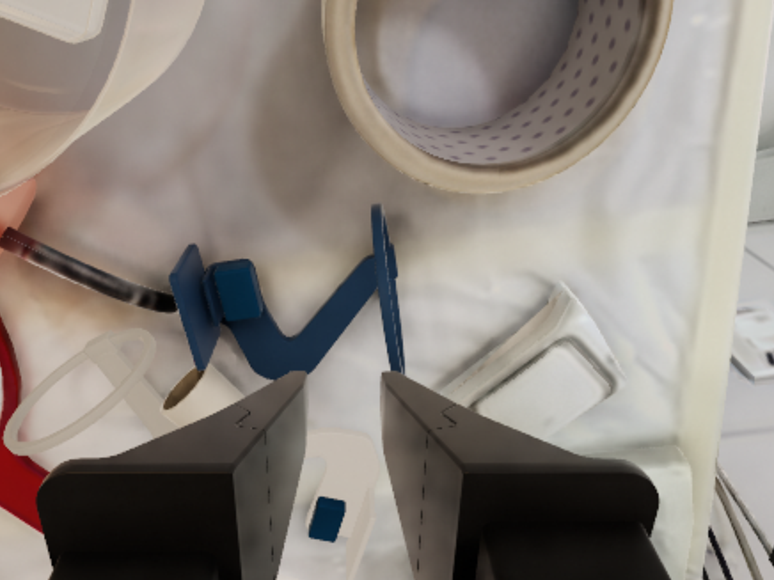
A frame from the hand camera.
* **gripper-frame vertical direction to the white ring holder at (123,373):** down
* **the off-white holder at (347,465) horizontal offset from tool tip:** right 2 mm
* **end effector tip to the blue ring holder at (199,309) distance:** 101 mm
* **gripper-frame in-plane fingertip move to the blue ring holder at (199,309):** left 52 mm; down 21 mm
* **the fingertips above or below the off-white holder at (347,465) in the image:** above
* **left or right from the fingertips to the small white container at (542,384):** right
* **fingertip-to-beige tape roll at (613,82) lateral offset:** right 74 mm
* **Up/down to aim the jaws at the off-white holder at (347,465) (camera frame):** down
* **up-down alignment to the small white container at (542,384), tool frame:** down 52 mm
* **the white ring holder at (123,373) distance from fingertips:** 141 mm
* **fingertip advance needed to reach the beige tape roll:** 58 mm
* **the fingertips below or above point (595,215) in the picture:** below
